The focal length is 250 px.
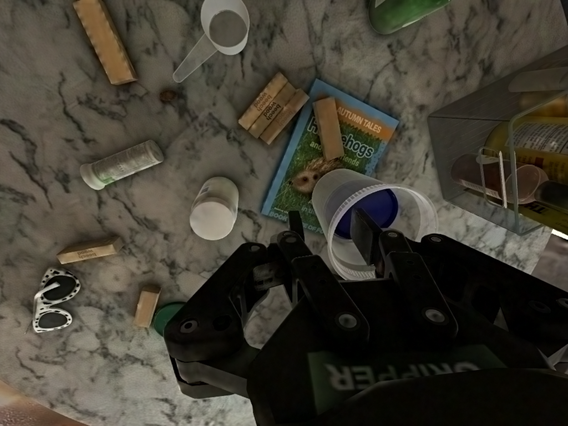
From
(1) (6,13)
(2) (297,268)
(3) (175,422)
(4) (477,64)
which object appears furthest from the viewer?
(3) (175,422)

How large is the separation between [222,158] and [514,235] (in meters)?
0.539

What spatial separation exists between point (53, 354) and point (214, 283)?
1.786ft

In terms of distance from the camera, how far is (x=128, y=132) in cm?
31.7

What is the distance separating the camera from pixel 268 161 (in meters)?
0.354

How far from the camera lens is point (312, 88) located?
31.8 cm

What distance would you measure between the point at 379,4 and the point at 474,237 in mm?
408

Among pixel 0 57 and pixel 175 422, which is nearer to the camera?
pixel 0 57

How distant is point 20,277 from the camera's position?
0.371 meters

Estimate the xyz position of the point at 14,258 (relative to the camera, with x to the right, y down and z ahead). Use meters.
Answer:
(-0.383, 0.065, 0.359)

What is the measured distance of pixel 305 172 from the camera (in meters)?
0.359

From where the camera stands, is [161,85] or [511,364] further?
[161,85]

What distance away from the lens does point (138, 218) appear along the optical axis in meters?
0.361

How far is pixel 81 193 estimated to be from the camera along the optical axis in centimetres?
33.7

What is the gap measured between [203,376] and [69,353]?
53.4cm

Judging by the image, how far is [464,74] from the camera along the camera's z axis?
1.130 ft

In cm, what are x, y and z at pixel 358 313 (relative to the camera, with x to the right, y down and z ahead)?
(2.2, 2.9, 7.4)
